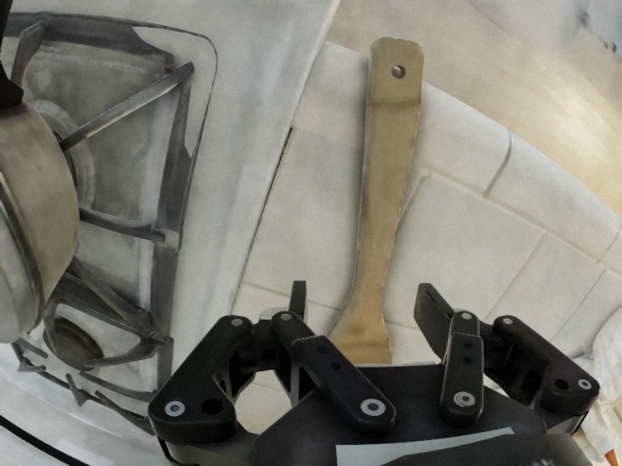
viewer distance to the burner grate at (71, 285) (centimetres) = 22.3
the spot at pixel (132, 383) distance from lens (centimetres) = 32.5
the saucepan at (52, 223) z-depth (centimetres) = 12.7
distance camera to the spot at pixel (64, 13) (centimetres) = 11.7
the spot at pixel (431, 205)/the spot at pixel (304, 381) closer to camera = spot at pixel (304, 381)
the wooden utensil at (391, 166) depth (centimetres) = 16.1
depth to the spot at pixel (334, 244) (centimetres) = 19.3
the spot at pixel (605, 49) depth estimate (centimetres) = 79.2
